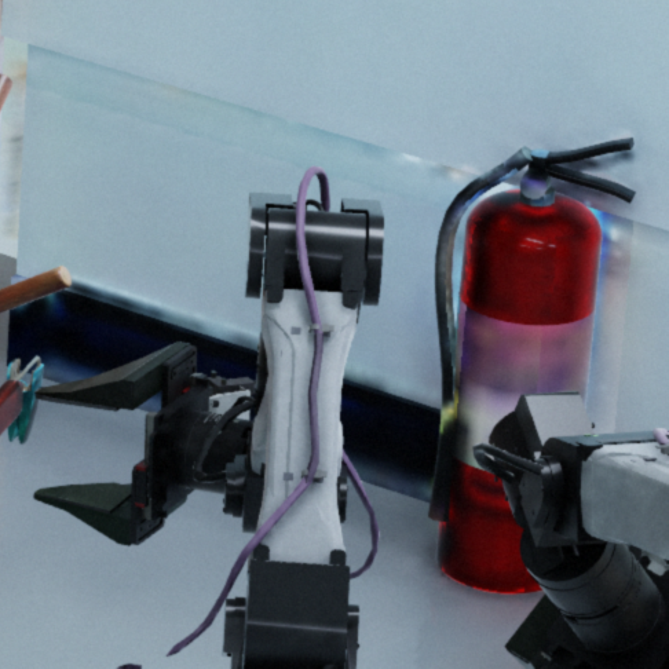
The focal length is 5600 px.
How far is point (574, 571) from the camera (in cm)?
335.7
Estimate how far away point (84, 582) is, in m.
5.73
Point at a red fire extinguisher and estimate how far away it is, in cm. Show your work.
Position in the image: (554, 278)
Edge pixels: (453, 579), (551, 151)
Size in pixels = √((551 - 453)² + (579 - 151)²) = 439 px
Physical size ≈ 46.6 cm
Depth = focal length · physical size / size in pixels = 5600 · 46.6 / 439 = 594.4 cm
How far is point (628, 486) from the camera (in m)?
3.24
